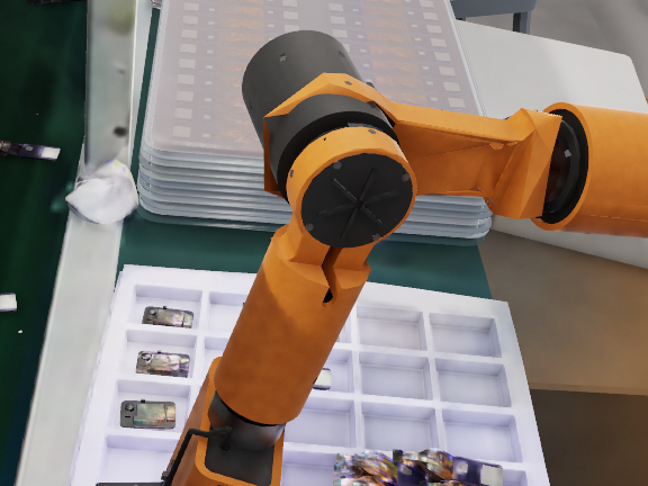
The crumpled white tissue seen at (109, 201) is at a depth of nine hundred sixty-eight millimetres.
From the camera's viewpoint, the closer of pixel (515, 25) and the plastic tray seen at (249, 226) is the plastic tray seen at (249, 226).
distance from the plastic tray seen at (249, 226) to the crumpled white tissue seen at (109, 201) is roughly one hundred twenty-six millimetres
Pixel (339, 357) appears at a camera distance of eight hundred sixty-nine millimetres.
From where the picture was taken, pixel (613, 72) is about one thousand six hundred fifty-two millimetres away.
